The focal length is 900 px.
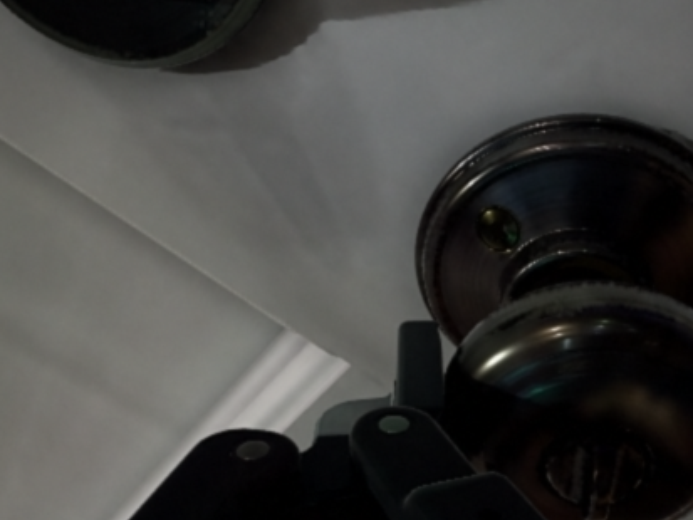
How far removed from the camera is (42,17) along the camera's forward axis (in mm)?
174

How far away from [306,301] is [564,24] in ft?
0.28

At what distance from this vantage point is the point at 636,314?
0.13 meters

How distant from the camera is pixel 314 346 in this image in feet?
0.75

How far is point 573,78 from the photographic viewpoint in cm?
16.9

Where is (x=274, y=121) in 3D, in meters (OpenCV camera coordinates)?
(-0.014, -0.028, 0.186)

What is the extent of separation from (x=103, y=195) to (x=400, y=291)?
0.07 metres

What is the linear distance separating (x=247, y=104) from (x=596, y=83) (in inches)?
2.70

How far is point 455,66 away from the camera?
17.2 centimetres

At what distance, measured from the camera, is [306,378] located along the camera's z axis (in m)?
0.23

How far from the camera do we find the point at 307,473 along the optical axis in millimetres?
118

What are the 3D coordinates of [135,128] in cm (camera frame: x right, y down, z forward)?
(-4.3, -2.7, 19.4)

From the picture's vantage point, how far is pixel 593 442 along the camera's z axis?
0.14m

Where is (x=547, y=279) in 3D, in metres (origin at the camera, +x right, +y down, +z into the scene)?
(0.039, 0.004, 0.172)

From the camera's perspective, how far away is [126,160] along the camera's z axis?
0.20 m

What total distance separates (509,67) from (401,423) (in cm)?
8.1
